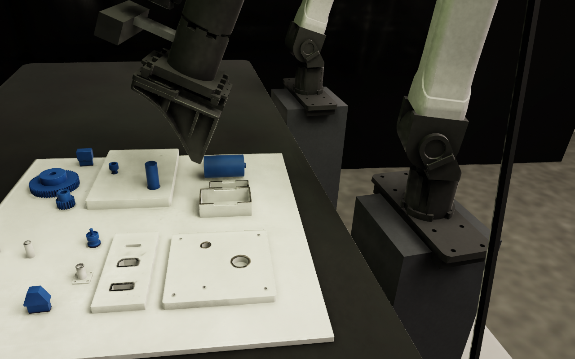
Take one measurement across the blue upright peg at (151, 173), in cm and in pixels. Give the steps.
True size ≈ 3.9 cm
Endpoints: (150, 160), (154, 189)
Apparent size = √((154 − 150)² + (189 − 160)²) = 29 px
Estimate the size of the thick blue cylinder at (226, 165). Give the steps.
True size ≈ 6.2 cm
Endpoints: (203, 167), (245, 165)
Apparent size = √((245 − 203)² + (167 − 165)²) = 42 px
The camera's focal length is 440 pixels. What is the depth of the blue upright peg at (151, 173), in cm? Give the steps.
Depth = focal length × true size ÷ apparent size = 440 × 3.9 ÷ 29 = 59.2 cm
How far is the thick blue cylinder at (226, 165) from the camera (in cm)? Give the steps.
Depth = focal length × true size ÷ apparent size = 440 × 6.2 ÷ 42 = 65.0 cm
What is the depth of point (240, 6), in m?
0.47
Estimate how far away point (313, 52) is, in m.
0.92
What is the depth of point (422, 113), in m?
0.49
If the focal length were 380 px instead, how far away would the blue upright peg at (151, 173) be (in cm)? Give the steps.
Depth = focal length × true size ÷ apparent size = 380 × 3.9 ÷ 29 = 51.1 cm
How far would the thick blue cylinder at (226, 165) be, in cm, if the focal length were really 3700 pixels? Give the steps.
Depth = focal length × true size ÷ apparent size = 3700 × 6.2 ÷ 42 = 546.2 cm
